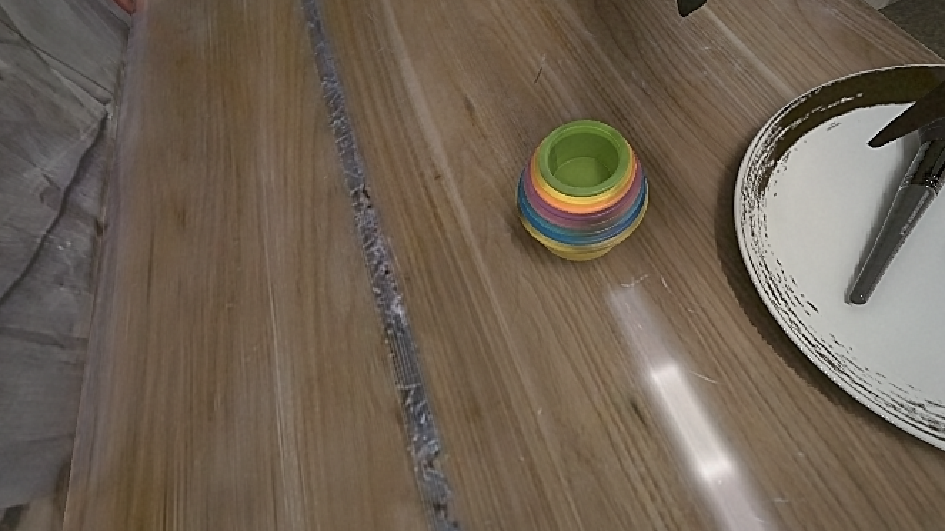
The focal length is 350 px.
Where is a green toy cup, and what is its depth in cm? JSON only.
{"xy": [578, 170], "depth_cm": 22.3}
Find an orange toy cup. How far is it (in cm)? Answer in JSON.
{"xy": [600, 206], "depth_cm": 19.0}
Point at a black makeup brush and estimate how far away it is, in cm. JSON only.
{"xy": [914, 196], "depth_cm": 21.6}
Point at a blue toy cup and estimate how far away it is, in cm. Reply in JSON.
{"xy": [556, 236], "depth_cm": 21.1}
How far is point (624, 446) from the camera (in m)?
0.212
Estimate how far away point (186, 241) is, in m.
0.328
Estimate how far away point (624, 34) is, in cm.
33.4
